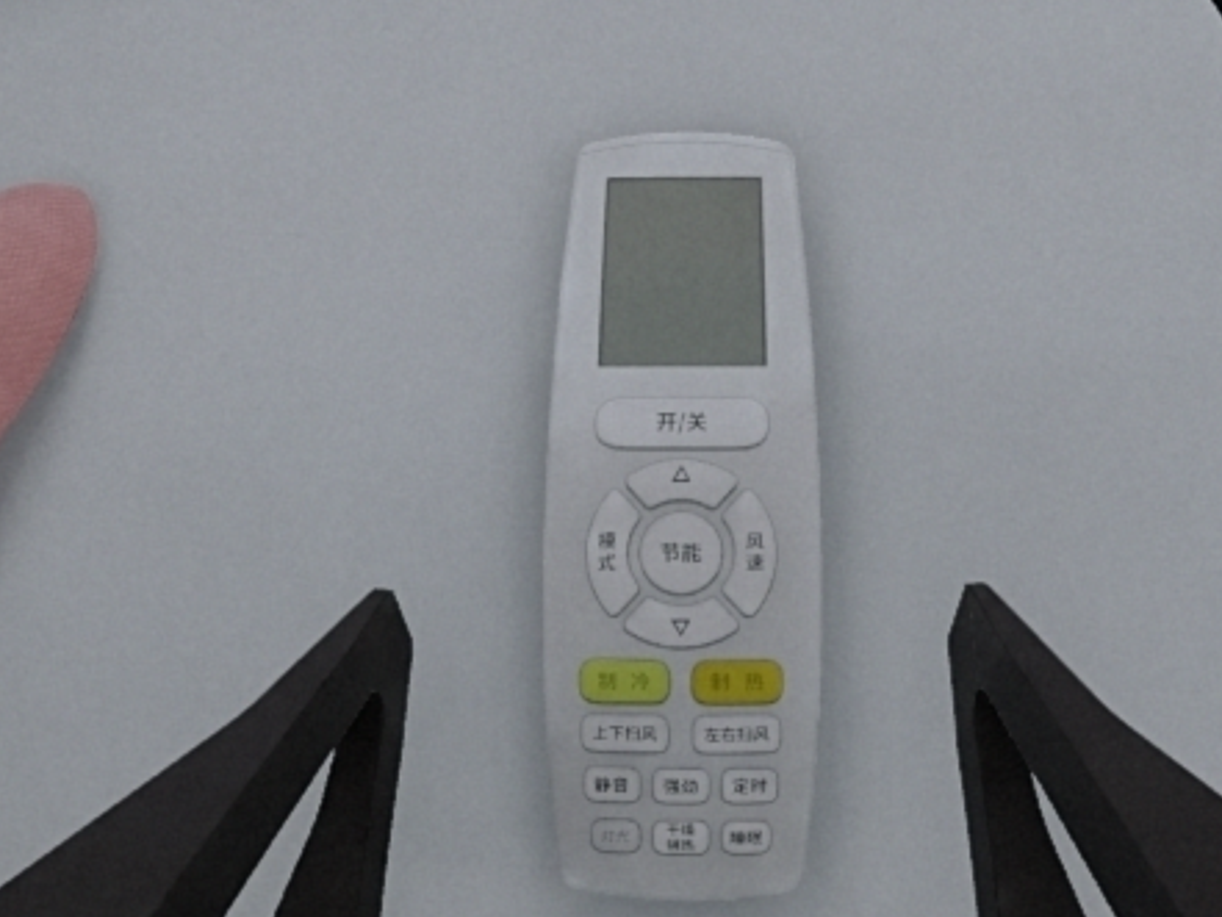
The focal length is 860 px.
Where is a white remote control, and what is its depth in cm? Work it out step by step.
Pixel: (707, 549)
Endpoints: (546, 516), (819, 516)
Apparent span = 819 - 546 = 273 px
Real span ≈ 5.0 cm
Distance from the camera = focal length * real span / apparent span = 860 * 5.0 / 273 = 15.8 cm
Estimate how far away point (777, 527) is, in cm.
15.4
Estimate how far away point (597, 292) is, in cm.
16.7
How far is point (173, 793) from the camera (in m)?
0.069
